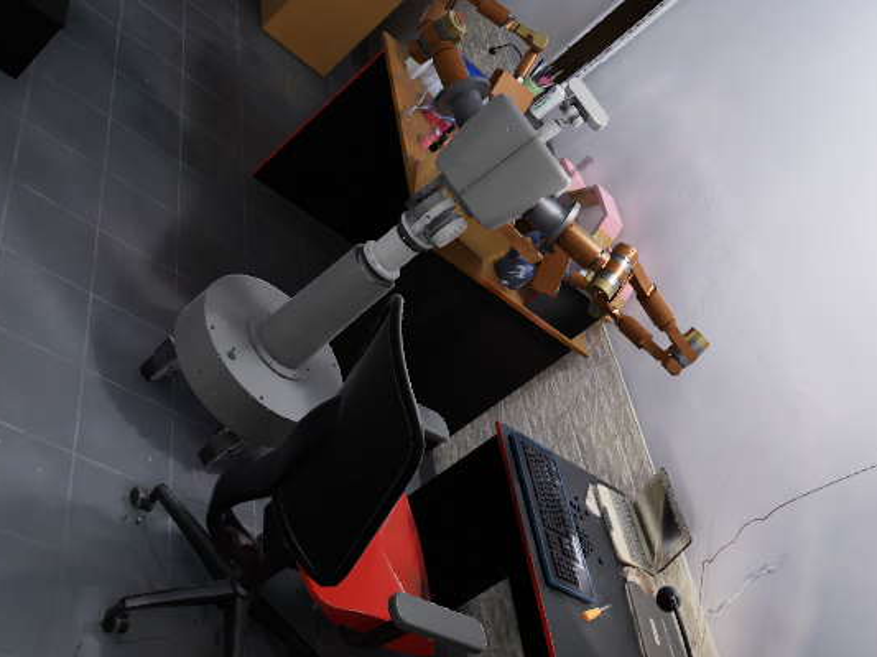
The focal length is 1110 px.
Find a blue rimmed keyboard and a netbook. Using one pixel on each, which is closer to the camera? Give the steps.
Blue rimmed keyboard: pixel (547, 506), depth ≈ 299.6 cm
Netbook: pixel (658, 516), depth ≈ 330.6 cm
Comparison: 299.6 < 330.6
Closer: blue rimmed keyboard
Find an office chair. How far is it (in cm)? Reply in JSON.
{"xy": [318, 501], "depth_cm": 253.3}
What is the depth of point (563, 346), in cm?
387.2
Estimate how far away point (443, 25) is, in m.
3.11
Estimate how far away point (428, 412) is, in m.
3.09
